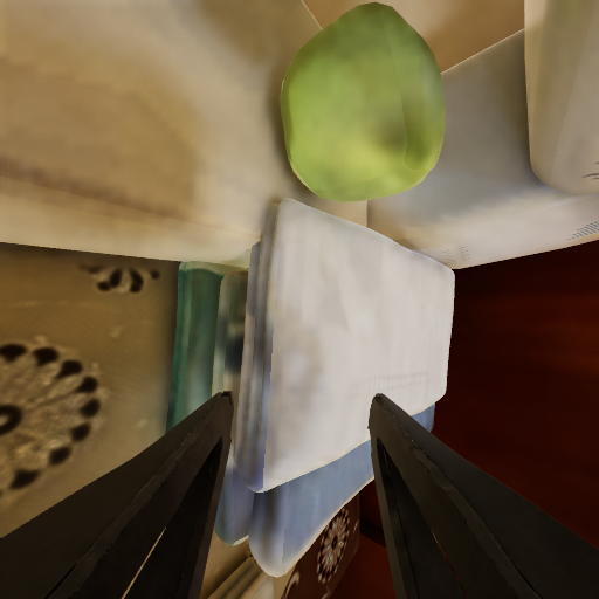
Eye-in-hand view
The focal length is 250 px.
**Question:** How far do you reckon the white towel at x=351, y=287 is from the spot at pixel x=208, y=424?
**Answer:** 9 centimeters

**Question:** Depth reading at the white towel at x=351, y=287?
**Answer:** The white towel at x=351, y=287 sits about 13 centimeters away.

**Question:** Judge whether the spot at pixel x=314, y=304 lies more than 20 centimeters away from the camera. Answer yes or no.
**Answer:** no

**Question:** How far is the spot at pixel x=208, y=424 from me, looking through this camera?
**Answer:** Roughly 7 centimeters.

**Question:** Which is the closer of the two, the spot at pixel x=59, y=280 or the spot at pixel x=438, y=366?
**Answer:** The spot at pixel x=59, y=280 is closer to the camera.

